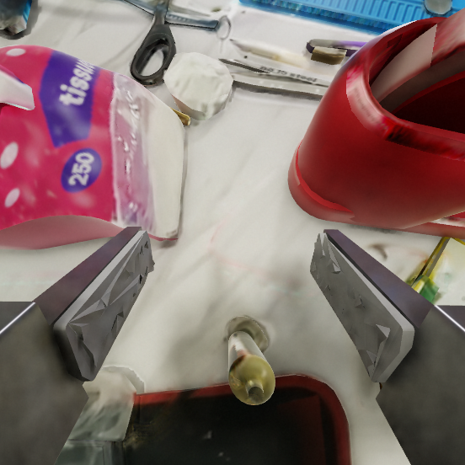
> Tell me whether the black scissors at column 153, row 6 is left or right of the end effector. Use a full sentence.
The side of the gripper that the black scissors at column 153, row 6 is on is the left.
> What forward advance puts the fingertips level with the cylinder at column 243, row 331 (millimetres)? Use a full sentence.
The along-axis distance from the fingertips to the cylinder at column 243, row 331 works out to 49 millimetres.
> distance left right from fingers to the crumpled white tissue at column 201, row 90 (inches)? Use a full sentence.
Measured sideways from the fingers, the position of the crumpled white tissue at column 201, row 90 is 0.9 inches to the left.
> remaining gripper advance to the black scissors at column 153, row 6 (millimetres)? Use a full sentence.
The gripper's remaining advance to be level with the black scissors at column 153, row 6 is 215 millimetres.
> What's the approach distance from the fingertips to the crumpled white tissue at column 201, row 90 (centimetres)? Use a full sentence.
Counting only the direction the gripper points, the crumpled white tissue at column 201, row 90 is ahead of the jaw tips by 14.3 centimetres.
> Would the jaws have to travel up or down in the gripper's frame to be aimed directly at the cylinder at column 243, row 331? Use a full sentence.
In the gripper's frame, pointing straight at the cylinder at column 243, row 331 requires the gripper to move down.
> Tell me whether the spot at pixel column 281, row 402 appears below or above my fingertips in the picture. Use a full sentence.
The spot at pixel column 281, row 402 appears below the fingertips in the picture.
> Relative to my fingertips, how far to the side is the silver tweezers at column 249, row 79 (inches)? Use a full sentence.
Relative to the jaws, the side-to-side position of the silver tweezers at column 249, row 79 is 0.6 inches to the right.
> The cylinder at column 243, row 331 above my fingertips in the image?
No.
